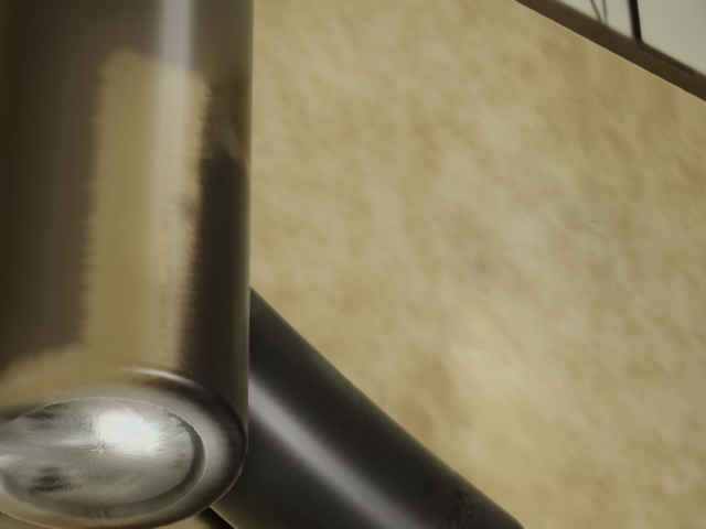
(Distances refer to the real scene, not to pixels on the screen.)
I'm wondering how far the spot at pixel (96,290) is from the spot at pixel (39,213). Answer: ~1.0 inches.
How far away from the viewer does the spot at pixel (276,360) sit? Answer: ~16.9 inches.
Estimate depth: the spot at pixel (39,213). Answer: ~16.0 inches.
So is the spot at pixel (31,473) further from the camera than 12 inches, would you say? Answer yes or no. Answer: Yes.
